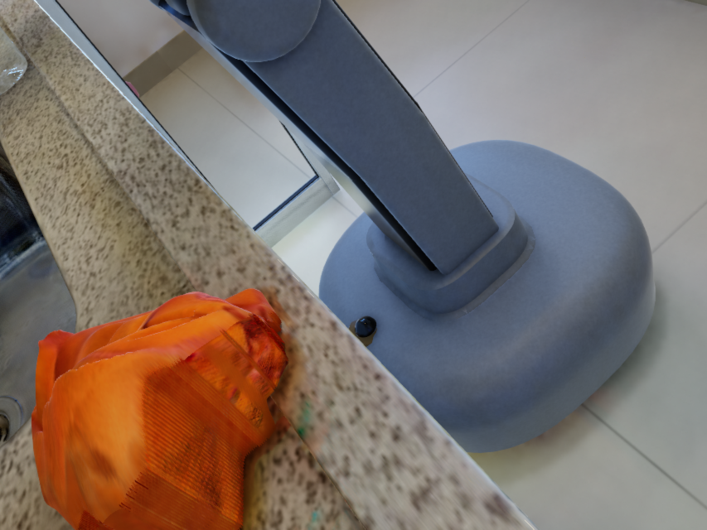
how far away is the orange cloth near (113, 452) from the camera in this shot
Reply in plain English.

The orange cloth near (113, 452) sits about 28.9 centimeters away.

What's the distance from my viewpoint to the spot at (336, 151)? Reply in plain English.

I'd estimate 90.8 centimeters.

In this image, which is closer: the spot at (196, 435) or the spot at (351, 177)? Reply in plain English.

It looks like the spot at (196, 435) is nearer.

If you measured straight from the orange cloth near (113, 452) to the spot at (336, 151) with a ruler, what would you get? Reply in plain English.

roughly 66.1 centimeters

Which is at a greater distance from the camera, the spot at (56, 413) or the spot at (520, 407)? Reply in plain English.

My answer is the spot at (520, 407).

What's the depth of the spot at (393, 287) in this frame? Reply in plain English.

It's about 125.5 centimeters away.

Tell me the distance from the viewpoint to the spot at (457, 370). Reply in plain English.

Somewhere near 111.0 centimeters.

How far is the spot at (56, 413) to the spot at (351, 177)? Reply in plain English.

It's about 69.5 centimeters.

